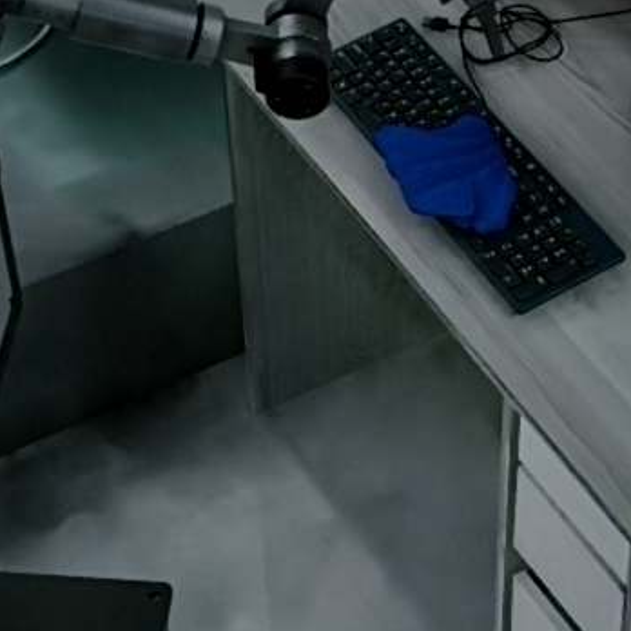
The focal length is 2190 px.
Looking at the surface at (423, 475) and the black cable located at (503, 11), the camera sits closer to the black cable located at (503, 11).
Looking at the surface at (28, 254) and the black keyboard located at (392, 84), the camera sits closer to the black keyboard located at (392, 84).
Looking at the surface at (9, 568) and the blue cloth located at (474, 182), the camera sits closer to the blue cloth located at (474, 182).
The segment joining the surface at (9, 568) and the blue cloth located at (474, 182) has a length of 3.2 ft.
